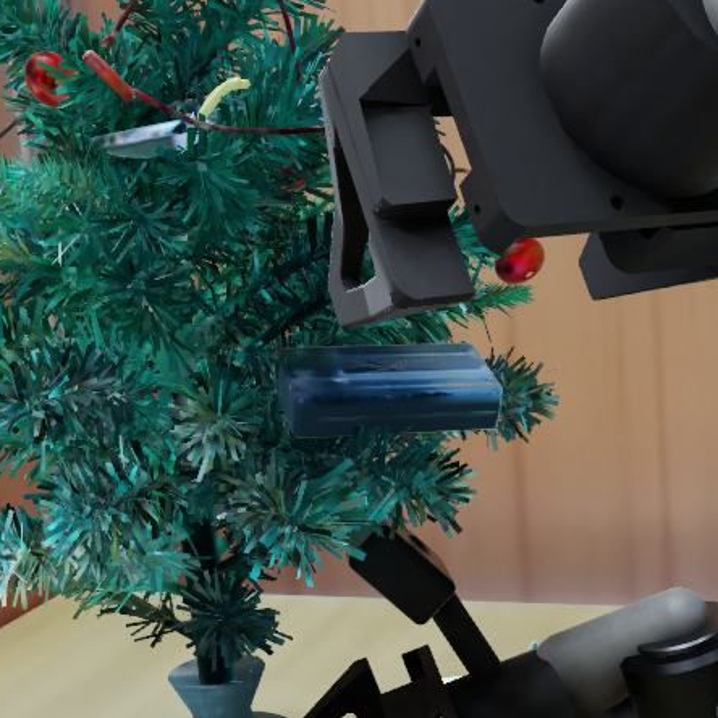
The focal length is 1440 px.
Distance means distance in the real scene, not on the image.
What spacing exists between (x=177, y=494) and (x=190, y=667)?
143 mm

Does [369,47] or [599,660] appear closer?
[369,47]

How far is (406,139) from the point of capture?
0.346 metres

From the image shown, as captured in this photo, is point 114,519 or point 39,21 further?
point 39,21

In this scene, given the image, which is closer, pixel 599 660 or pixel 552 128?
pixel 552 128

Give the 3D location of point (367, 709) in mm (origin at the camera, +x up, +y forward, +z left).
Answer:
(-157, 633, -4)

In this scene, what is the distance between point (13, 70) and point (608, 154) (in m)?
0.261

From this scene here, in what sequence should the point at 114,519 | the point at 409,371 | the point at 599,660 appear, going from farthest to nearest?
the point at 599,660
the point at 409,371
the point at 114,519

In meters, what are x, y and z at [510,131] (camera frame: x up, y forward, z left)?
(0.051, 0.328, -0.034)

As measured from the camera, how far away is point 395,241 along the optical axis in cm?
34.0

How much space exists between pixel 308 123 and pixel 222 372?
0.289ft

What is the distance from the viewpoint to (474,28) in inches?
13.31

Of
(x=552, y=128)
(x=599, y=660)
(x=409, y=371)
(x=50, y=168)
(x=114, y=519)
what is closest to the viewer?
(x=552, y=128)

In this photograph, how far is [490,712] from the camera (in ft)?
1.885

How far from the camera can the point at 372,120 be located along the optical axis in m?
0.345

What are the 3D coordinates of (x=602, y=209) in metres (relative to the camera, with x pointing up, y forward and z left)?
(0.034, 0.328, -0.055)

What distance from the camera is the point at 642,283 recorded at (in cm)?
42.6

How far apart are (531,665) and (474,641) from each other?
1.03 inches

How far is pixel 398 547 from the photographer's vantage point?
1.842ft

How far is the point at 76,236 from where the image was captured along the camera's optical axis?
49.8 cm

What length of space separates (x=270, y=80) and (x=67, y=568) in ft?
0.629

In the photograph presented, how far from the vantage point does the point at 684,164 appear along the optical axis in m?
0.326

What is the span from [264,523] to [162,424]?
0.121 meters
